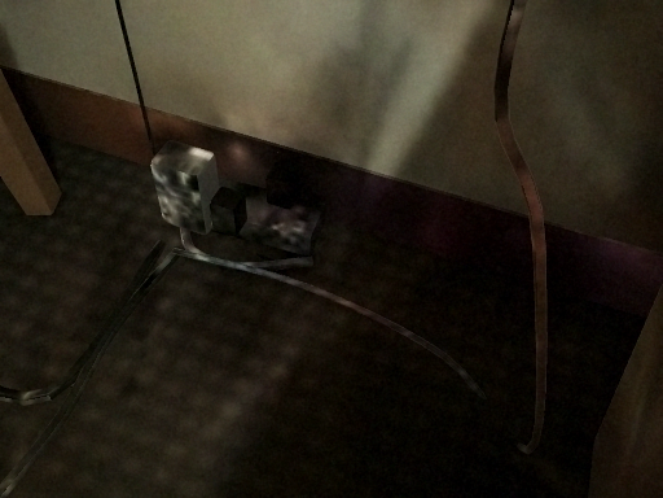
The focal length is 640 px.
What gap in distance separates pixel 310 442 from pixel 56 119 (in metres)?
0.479

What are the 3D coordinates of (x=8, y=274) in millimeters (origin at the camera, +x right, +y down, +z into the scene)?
(-318, 25, 630)

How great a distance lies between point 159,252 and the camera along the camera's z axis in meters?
0.649

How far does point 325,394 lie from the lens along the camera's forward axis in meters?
0.560

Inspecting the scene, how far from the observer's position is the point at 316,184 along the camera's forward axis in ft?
2.166

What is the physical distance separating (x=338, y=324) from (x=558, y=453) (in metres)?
0.221

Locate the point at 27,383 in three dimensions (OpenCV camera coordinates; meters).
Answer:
(-0.264, 0.116, 0.555)

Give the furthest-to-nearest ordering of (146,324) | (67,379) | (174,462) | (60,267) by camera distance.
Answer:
(60,267) > (146,324) > (67,379) > (174,462)

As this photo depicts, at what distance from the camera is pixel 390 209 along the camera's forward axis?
64.7 cm

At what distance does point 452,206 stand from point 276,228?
0.574 feet

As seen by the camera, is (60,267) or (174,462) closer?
(174,462)

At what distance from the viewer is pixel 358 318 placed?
0.613m

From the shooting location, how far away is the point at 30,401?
53.9cm

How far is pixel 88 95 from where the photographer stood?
68.7cm

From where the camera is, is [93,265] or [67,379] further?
[93,265]

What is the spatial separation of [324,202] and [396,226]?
0.081 metres

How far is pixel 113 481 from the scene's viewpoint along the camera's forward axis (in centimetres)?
50.3
